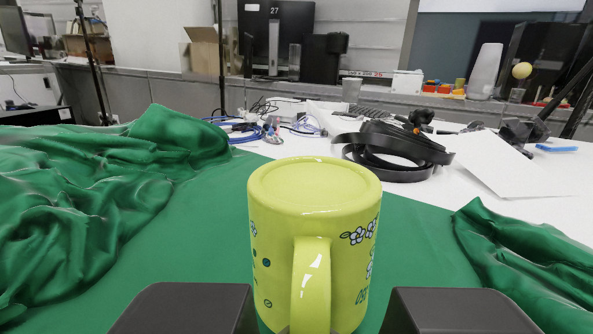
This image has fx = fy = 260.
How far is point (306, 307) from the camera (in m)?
0.109
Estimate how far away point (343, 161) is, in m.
0.190
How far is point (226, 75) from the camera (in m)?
1.834
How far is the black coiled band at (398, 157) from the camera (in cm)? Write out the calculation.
Real span ≈ 22.7 cm
Edges: (339, 134), (436, 172)
Span in pixels = √((436 - 339)² + (172 - 134)²) = 104 px
Distance = focal length · real span / span in pixels = 260 · 22.7 / 104 = 56.8 cm
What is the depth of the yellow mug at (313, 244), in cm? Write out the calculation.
Real span ≈ 7.4 cm
Edges: (250, 244), (375, 244)
Span in pixels = 375 - 250 = 125 px
Distance = focal length · real span / span in pixels = 260 · 7.4 / 125 = 15.4 cm
